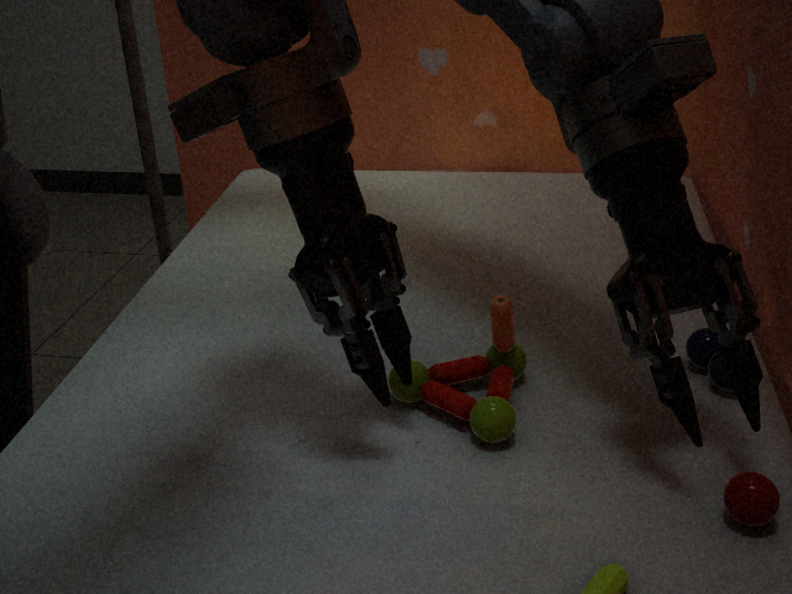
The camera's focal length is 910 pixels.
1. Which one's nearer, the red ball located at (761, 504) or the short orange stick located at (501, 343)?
The red ball.
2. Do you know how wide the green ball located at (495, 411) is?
3.4 centimeters.
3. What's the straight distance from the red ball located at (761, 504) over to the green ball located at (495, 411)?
18.9 centimeters.
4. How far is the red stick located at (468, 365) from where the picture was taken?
74.0 centimeters.
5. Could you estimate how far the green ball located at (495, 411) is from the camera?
66.8 centimeters.
